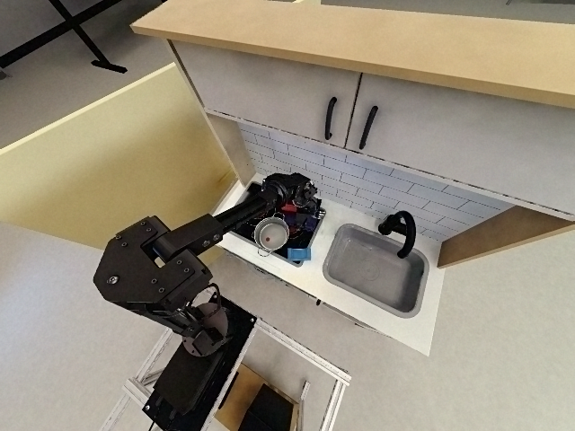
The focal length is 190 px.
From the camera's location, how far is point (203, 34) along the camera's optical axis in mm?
234

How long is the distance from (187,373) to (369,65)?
597mm

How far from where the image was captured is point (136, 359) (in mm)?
1064

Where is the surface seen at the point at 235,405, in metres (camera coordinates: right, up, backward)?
(-0.234, -0.859, -0.871)

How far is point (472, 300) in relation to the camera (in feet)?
3.38

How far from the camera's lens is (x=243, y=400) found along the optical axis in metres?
0.88

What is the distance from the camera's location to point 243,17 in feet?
0.80

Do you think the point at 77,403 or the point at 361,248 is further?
the point at 77,403

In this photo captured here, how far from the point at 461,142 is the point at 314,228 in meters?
0.38

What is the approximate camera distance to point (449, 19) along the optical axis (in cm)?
19.5

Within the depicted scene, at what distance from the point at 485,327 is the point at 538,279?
0.42 m

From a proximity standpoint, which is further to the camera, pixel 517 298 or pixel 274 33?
pixel 517 298

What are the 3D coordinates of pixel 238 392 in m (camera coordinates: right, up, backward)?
(-0.226, -0.819, -0.889)

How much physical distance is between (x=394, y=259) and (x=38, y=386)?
1926 millimetres

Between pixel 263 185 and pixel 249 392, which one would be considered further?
pixel 249 392

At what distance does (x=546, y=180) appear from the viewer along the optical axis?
21.7 centimetres

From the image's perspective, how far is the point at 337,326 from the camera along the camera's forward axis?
1040mm

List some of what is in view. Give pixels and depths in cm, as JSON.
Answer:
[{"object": "silver metal pot", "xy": [260, 232], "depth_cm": 57.6}, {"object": "blue block", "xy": [306, 253], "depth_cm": 51.0}]
